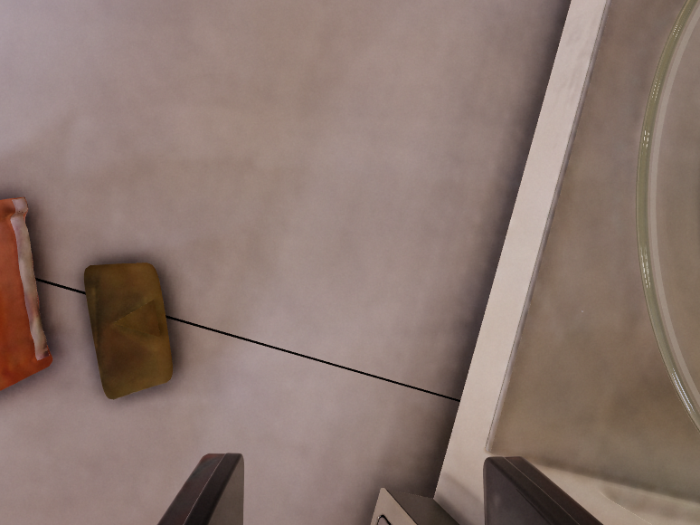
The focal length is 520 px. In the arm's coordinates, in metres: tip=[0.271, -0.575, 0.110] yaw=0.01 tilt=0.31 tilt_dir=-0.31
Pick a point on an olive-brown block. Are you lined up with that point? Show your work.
Olive-brown block: pixel (139, 310)
Spot straight below the gripper: (232, 331)
Error right in the image: about -0.047 m
Error up in the image: about 0.014 m
Image right, in the arm's axes = (cos(yaw), sin(yaw)) = (cos(0.01), sin(0.01)) = (1.000, 0.010)
Image up, in the arm's axes = (-sin(yaw), cos(yaw)) = (-0.010, 1.000)
Move = error right * image right + error up * image up = -0.047 * (1.000, 0.010) + 0.014 * (-0.010, 1.000) = (-0.047, 0.014) m
Goal = tip + move = (0.271, -0.575) + (-0.047, 0.014) = (0.224, -0.561) m
Distance to move = sqrt((-0.047)^2 + 0.014^2) = 0.049 m
Lined up (within 0.02 m)? 0.049 >= 0.02, so no
